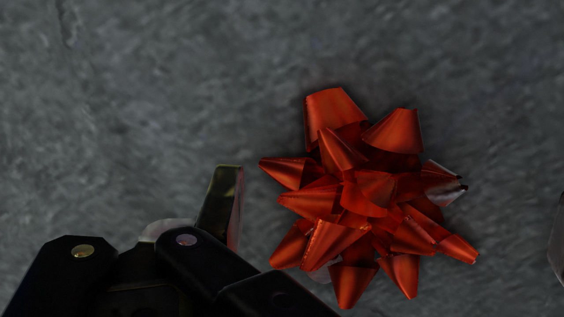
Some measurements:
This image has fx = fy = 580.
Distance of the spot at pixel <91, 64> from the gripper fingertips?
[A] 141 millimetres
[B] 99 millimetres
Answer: [B]
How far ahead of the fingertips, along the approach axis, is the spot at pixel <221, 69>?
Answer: 20 millimetres
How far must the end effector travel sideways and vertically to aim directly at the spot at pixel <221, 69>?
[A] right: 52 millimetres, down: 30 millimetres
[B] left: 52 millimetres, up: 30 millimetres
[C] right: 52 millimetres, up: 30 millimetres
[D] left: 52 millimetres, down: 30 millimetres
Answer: [B]
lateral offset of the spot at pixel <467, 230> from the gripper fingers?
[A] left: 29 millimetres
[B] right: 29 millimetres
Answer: [B]
